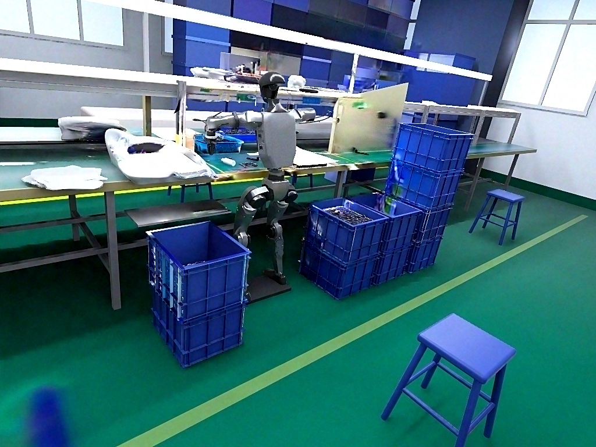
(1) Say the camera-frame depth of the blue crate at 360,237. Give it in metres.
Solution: 2.28 m
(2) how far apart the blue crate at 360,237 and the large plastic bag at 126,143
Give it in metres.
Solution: 1.39 m
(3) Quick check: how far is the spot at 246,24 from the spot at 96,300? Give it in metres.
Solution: 2.04 m
